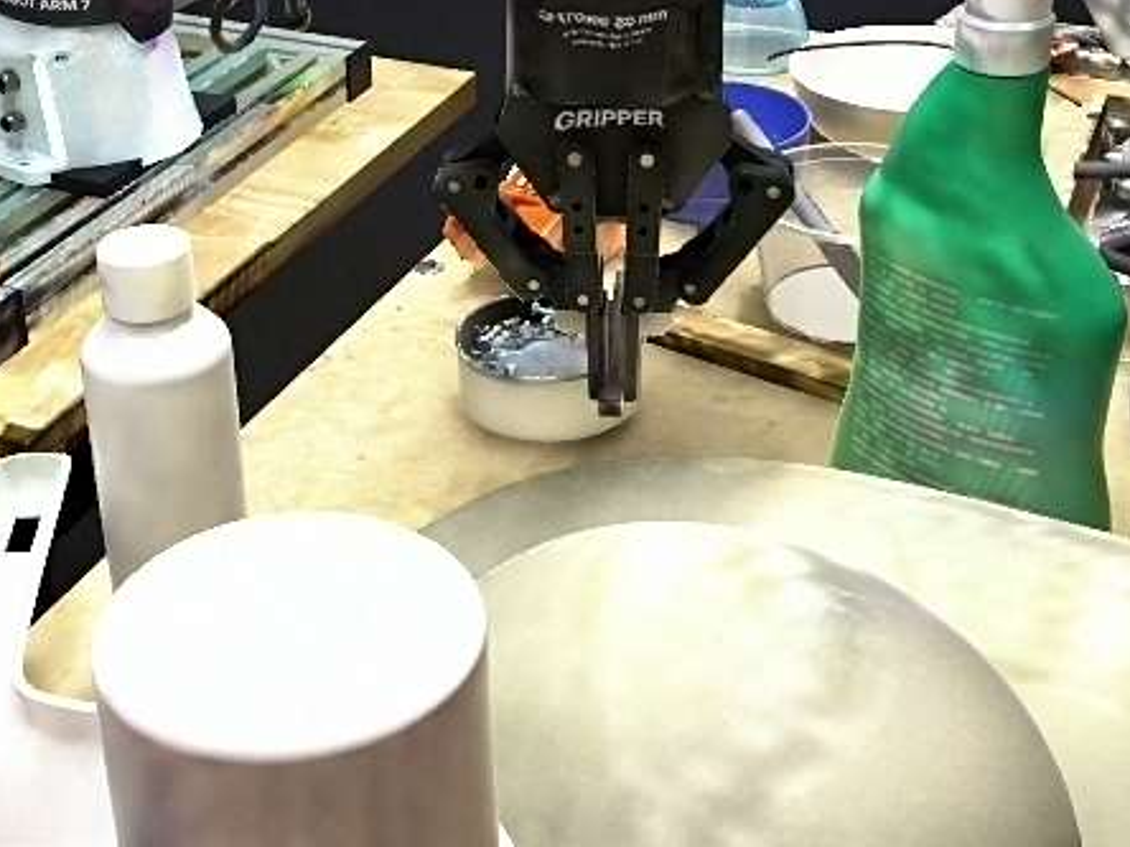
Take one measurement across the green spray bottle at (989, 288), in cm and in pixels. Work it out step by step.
True size ≈ 10.1 cm
Edge pixels: (860, 273), (1124, 304)
Size in the image = √((1124 - 860)² + (304 - 273)²) = 266 px
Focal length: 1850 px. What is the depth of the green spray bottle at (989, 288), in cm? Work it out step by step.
Distance = focal length · true size / size in the image = 1850 · 10.1 / 266 = 70.2 cm
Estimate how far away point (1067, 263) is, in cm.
66.2
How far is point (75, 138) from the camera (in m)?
1.275
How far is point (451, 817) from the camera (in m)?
0.277
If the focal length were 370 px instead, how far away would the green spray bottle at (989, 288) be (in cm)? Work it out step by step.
Distance = focal length · true size / size in the image = 370 · 10.1 / 266 = 14.0 cm
